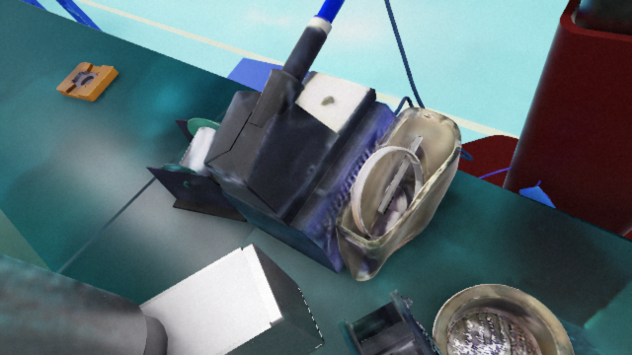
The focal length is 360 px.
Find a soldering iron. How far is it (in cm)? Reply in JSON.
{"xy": [301, 48], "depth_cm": 27.8}
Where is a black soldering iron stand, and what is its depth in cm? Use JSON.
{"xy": [282, 142], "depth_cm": 27.3}
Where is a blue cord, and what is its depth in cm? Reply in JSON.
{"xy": [399, 43], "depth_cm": 37.0}
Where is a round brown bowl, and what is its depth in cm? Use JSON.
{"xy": [544, 328], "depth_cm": 26.1}
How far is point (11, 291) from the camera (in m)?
0.10
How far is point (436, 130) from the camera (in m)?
0.33
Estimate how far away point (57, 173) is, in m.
0.56
